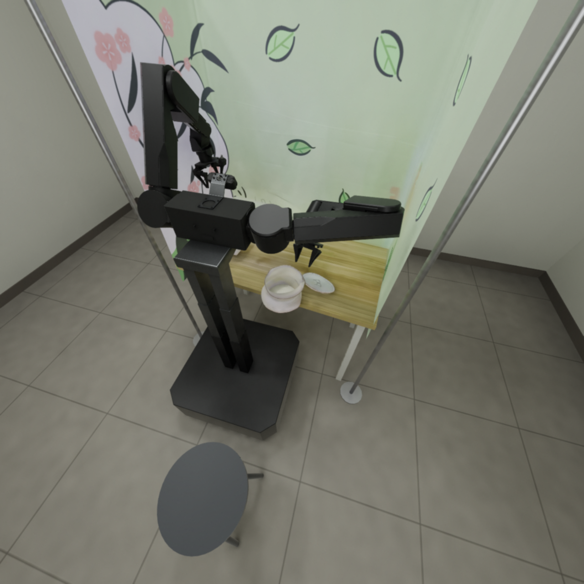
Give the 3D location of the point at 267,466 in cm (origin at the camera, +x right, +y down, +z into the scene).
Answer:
(-13.4, 94.0, 131.6)

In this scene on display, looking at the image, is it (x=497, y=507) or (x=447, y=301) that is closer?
(x=497, y=507)

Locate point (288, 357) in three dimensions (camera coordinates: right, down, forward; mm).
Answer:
(-23, 393, 1461)

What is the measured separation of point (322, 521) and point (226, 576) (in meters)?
0.465

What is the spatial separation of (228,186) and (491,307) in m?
2.317

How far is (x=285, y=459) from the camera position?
1336mm

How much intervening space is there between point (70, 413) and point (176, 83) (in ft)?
5.999

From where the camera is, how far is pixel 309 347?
177.9 centimetres

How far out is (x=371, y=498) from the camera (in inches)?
48.66

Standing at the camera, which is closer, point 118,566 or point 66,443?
point 118,566

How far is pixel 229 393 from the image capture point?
4.326 feet

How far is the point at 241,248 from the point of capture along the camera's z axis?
800 mm

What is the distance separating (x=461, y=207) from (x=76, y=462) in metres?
2.048

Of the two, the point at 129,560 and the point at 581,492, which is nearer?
the point at 129,560

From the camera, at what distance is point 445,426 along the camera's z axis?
1460mm

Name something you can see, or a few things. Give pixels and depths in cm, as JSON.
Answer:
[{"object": "white round container", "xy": [278, 299], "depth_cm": 101.6}, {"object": "stool", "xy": [217, 508], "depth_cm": 86.6}]

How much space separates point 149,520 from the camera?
1167 mm

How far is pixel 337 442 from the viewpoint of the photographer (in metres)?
1.395
